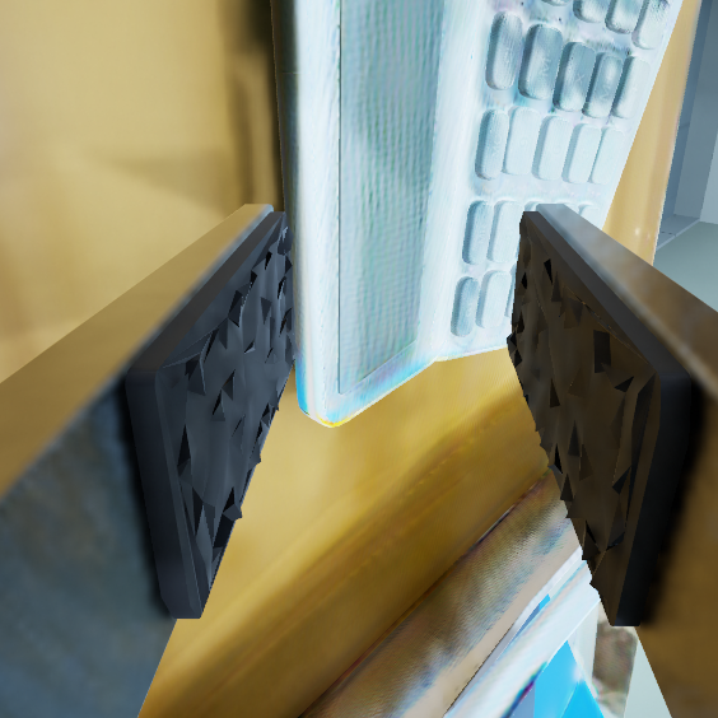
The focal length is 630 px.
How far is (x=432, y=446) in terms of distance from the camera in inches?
8.40

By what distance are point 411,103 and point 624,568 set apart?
0.10 metres

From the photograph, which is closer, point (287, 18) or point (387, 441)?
point (287, 18)

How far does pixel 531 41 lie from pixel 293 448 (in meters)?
0.11

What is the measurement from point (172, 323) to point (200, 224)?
0.08 meters

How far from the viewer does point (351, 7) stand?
0.353 ft

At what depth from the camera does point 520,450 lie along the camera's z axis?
268 mm

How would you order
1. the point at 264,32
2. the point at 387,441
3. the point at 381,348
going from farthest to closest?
the point at 387,441, the point at 381,348, the point at 264,32

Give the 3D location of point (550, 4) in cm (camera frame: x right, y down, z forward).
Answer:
(4.4, -8.1, 14.2)

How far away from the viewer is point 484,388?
22.8 centimetres

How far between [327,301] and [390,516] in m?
0.10

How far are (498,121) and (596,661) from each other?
1.132ft

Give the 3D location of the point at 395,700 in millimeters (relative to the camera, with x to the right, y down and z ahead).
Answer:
(10, 96, 177)

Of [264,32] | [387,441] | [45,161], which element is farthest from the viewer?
[387,441]

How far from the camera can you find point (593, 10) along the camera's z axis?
148 mm

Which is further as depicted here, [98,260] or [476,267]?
[476,267]

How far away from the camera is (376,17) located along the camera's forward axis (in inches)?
4.40

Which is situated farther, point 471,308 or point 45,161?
point 471,308

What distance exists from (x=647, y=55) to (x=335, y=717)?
21.2 centimetres

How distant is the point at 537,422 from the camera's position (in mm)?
72

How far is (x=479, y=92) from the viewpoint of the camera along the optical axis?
137 mm

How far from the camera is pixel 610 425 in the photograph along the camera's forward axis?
0.05m

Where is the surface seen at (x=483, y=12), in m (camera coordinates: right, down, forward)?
(0.026, -0.073, 0.131)
